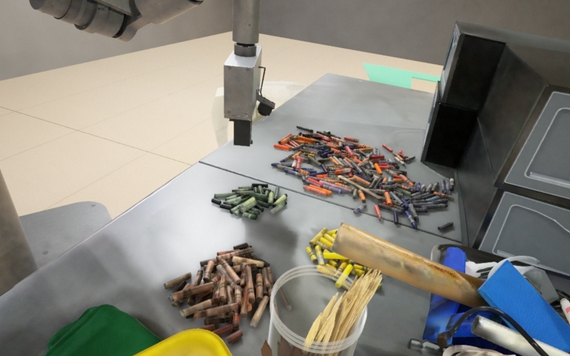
**Question:** Say whether the spot at 375,231 sits closer to the lens than the spot at 116,339 does.
**Answer:** no

**Question:** Say whether the spot at 34,260 sits closer to the lens than the spot at 560,176 does.
**Answer:** no

**Question:** Say whether the brown cylinder at 370,252 sits closer to the lens than the spot at 241,159 does.
**Answer:** yes

**Question:** Say whether the spot at 81,210 sits closer to the lens than the spot at 323,137 does.
**Answer:** no

**Question:** Now find how far the spot at 81,210 is from the brown cylinder at 370,252. Roughly is fine.
**Answer:** 100 centimetres

